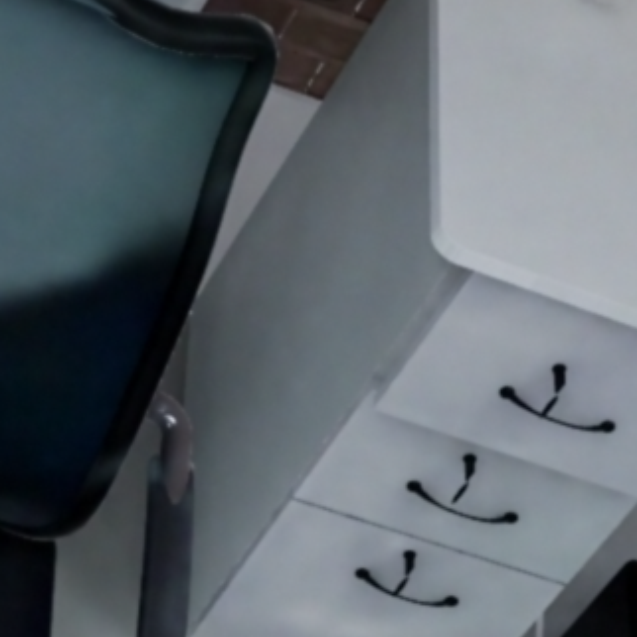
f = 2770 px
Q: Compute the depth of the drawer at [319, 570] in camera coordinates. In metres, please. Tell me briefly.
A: 2.77 meters, roughly.
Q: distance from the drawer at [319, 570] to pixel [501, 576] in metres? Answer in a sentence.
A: That's roughly 0.18 meters.
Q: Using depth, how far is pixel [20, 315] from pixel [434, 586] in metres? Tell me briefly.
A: About 0.77 meters apart.
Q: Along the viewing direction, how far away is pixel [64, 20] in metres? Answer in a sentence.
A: It's roughly 2.05 meters from the lens.
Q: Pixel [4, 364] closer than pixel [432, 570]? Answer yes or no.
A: Yes.
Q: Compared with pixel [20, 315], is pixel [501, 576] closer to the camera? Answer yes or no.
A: No.
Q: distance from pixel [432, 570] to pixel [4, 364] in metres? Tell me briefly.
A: About 0.73 meters apart.
